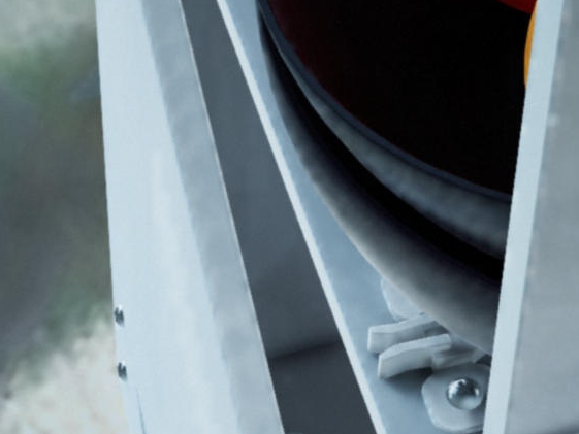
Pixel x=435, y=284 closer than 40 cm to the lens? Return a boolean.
false
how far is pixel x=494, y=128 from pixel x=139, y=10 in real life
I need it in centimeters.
10.5
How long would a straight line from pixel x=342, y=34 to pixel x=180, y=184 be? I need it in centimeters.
6.8
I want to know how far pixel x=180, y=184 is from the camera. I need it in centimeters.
67.6
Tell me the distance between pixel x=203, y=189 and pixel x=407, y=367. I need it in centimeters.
6.5
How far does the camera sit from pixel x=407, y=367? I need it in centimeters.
63.7
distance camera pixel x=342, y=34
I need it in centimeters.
62.4
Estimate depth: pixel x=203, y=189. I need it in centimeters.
67.1
